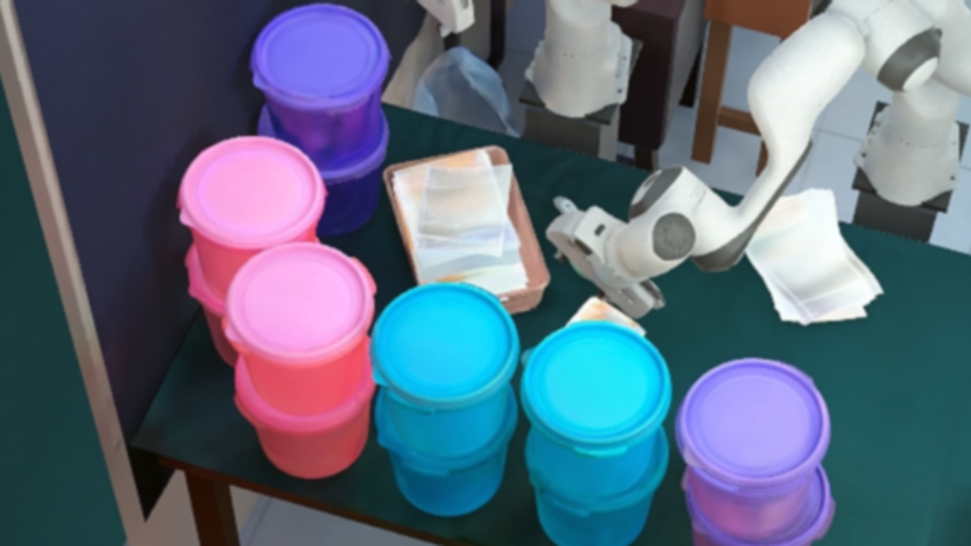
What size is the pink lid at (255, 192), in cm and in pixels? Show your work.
Physical size ~ 21.0 cm
Opposite edges: (180, 192), (324, 192)
Size in pixels = 324 - 180 = 144 px
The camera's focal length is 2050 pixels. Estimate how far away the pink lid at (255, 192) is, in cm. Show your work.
Depth = focal length * physical size / size in pixels = 2050 * 21.0 / 144 = 299.0 cm
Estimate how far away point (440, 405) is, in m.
2.863
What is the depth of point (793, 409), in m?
2.868
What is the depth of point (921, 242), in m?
3.515
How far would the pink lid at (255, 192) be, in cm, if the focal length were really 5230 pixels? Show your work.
Depth = focal length * physical size / size in pixels = 5230 * 21.0 / 144 = 762.7 cm
